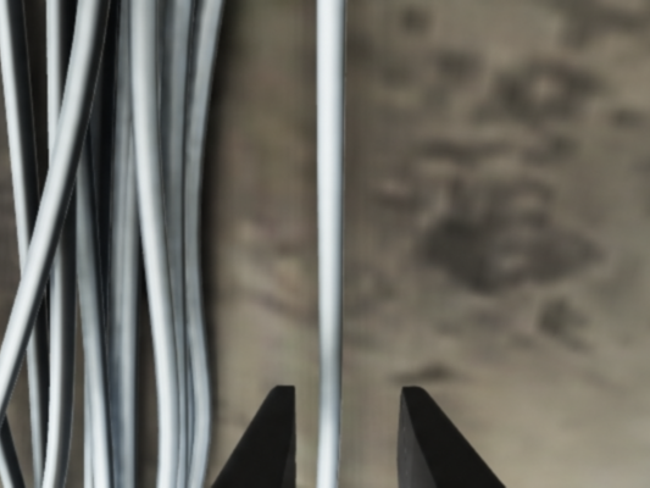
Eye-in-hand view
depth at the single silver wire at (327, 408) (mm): 136
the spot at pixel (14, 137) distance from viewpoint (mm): 123
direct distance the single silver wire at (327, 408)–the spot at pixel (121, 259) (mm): 38
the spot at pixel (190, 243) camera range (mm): 130
